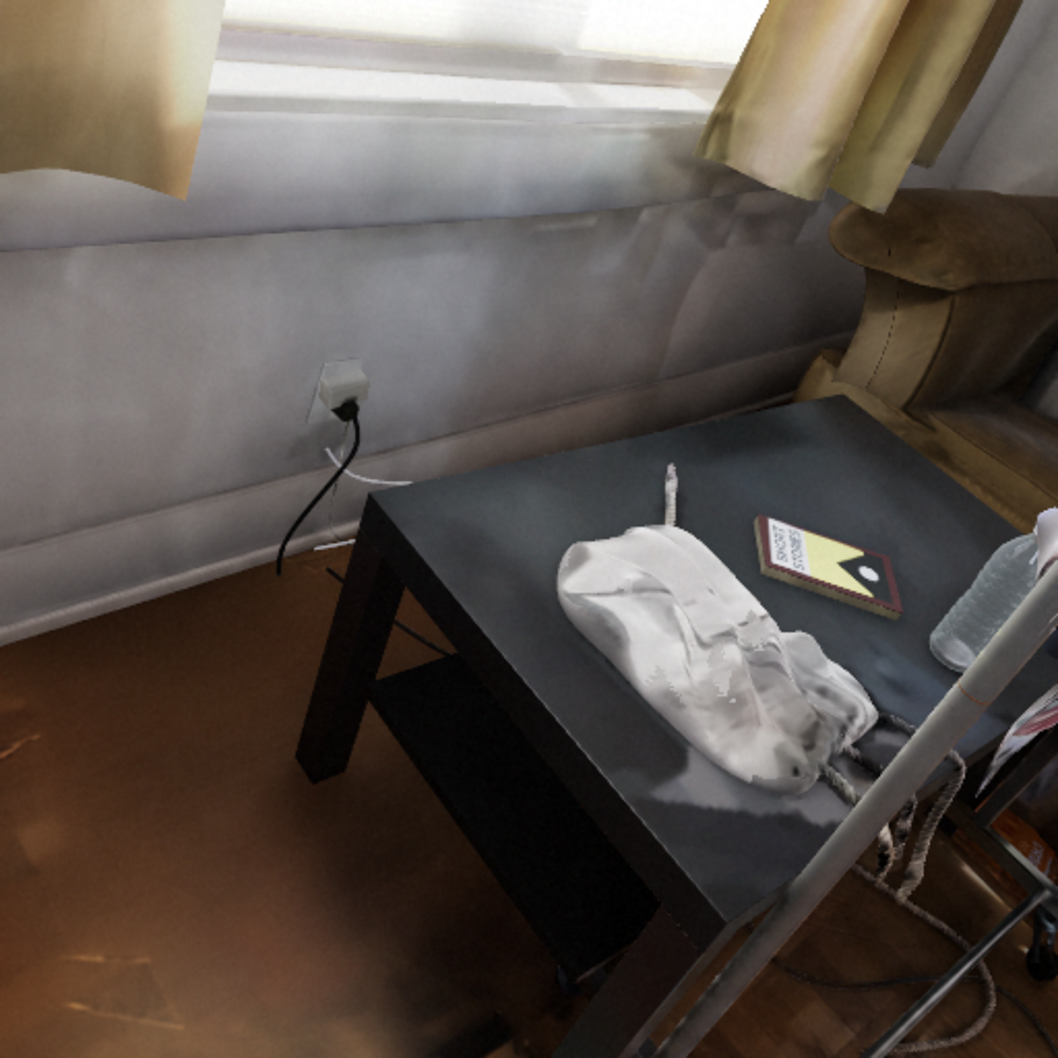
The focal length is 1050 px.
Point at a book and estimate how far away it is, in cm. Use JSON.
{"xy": [794, 554], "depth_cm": 124.8}
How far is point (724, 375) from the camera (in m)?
2.34
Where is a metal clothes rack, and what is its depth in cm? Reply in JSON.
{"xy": [1025, 618], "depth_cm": 69.2}
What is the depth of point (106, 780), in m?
1.26
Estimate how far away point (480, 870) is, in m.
1.33
